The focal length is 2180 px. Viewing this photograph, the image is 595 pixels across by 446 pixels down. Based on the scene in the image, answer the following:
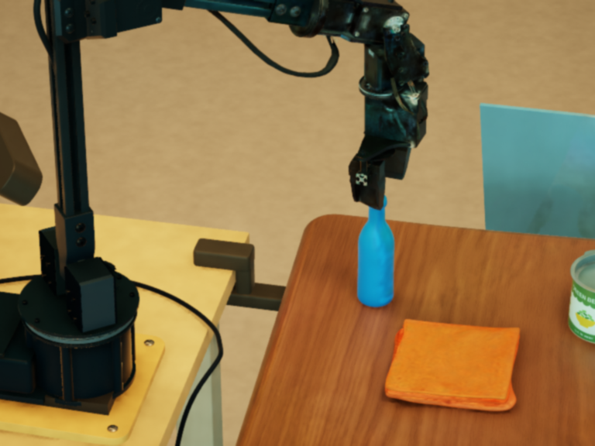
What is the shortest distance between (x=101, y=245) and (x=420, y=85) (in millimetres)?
376

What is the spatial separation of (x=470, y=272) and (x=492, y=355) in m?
0.141

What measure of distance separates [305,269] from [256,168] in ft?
4.810

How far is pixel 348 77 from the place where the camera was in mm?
3682

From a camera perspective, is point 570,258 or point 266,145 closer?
point 570,258

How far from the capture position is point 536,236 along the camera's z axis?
79.79 inches

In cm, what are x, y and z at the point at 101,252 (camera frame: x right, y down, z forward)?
(-18.2, 2.7, 201.7)

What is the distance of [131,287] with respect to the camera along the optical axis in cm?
181.3

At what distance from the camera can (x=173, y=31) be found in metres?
3.820

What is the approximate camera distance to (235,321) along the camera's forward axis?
3.101 meters

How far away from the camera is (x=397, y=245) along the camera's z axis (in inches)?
79.34

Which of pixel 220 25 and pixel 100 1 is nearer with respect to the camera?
pixel 100 1

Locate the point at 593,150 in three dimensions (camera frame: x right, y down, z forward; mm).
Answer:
(287, -70, 2106)

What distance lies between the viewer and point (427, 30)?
3817 mm

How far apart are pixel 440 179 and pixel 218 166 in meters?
0.351

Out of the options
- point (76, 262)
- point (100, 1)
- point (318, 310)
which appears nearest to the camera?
point (100, 1)

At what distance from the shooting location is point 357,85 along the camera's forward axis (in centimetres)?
365.8
